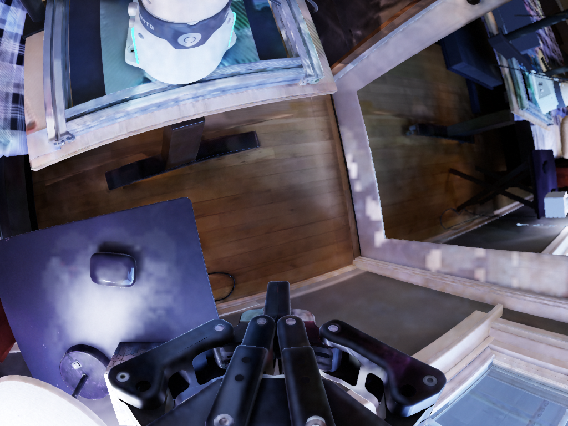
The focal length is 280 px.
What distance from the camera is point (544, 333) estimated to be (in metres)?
0.425

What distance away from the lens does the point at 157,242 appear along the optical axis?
19.03 inches

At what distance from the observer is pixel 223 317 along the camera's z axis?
1.059m

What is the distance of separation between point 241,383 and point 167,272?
1.518 ft

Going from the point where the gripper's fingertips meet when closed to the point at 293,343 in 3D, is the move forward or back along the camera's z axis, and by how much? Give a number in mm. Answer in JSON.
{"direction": "back", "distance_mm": 61}

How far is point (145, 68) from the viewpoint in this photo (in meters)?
0.355

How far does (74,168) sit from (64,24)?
0.806 metres

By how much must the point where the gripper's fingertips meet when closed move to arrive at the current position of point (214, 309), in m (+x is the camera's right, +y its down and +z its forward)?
(-0.132, 0.141, 0.354)

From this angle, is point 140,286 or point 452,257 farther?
point 452,257

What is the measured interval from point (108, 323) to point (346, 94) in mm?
1294

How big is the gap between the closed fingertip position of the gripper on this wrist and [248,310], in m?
0.033

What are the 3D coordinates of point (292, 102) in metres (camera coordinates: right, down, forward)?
(0.041, -0.531, 1.285)

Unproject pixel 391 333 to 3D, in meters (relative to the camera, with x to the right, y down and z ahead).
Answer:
(0.307, 0.341, 0.709)

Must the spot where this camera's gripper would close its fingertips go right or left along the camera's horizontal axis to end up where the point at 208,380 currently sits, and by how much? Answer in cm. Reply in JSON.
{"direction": "left", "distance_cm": 3.0}

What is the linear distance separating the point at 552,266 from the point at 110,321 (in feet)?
3.461

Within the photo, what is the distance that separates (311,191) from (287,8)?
92.5 centimetres

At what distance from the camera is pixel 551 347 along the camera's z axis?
0.385 meters

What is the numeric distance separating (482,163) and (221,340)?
33.96 inches

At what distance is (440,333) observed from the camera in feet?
2.060

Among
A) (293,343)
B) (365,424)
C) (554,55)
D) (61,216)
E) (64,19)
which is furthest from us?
(61,216)

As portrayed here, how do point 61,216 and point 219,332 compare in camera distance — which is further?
point 61,216

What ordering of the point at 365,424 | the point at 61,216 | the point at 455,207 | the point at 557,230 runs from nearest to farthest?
the point at 365,424 < the point at 557,230 < the point at 455,207 < the point at 61,216

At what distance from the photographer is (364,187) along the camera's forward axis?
1.278 meters

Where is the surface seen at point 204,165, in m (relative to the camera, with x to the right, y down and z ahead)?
(-0.335, -0.201, 1.147)

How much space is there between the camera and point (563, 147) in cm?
42.5

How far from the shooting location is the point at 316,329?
0.121m

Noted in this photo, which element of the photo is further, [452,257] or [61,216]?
[61,216]
